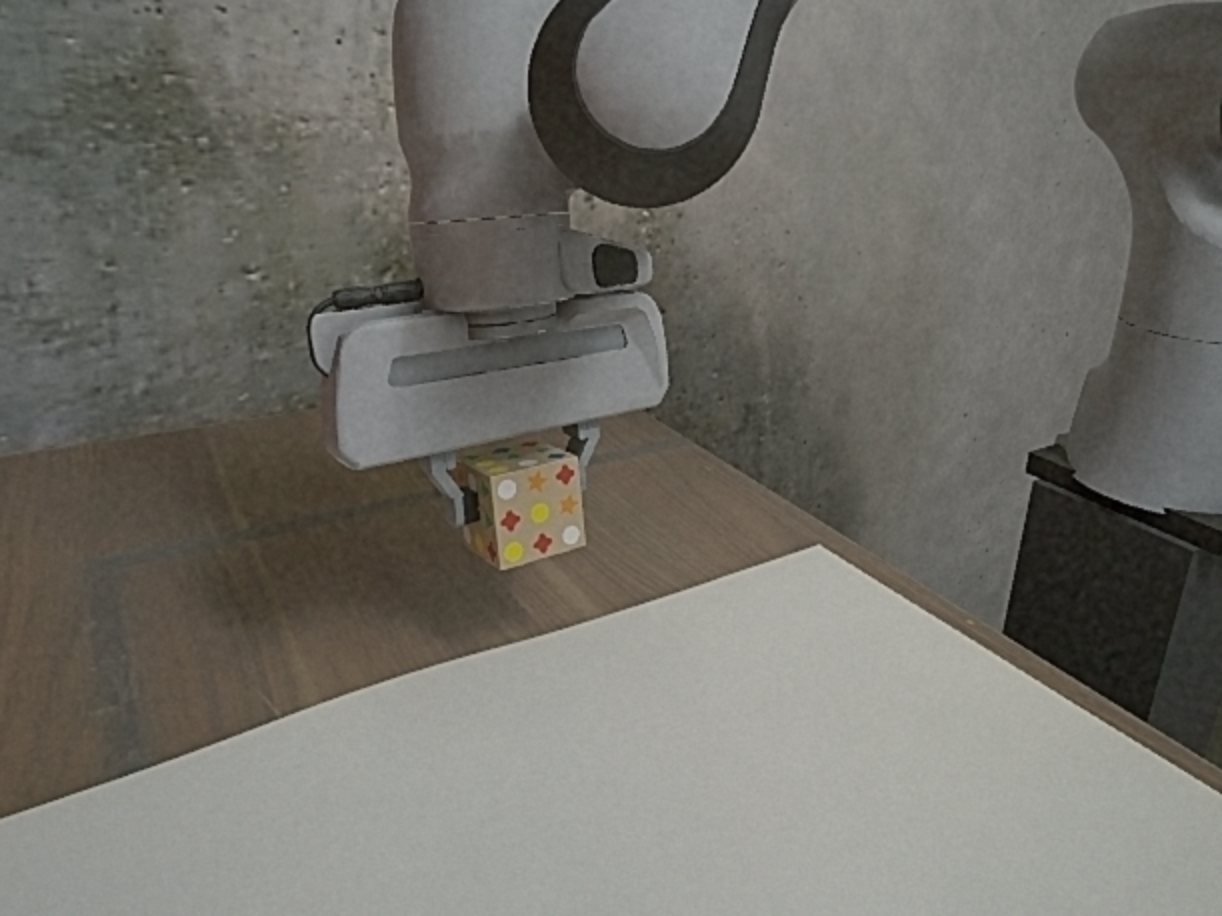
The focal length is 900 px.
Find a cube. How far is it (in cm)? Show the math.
Pixel: (511, 503)
Edges: (480, 510), (581, 498)
Span in the image = √((581 - 480)² + (510 - 498)²) = 102 px
Actual span ≈ 5.7 cm
Depth = focal length × actual span / span in the image = 900 × 5.7 / 102 = 50.3 cm
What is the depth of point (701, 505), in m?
0.722
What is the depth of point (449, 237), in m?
0.455
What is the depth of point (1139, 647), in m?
0.739
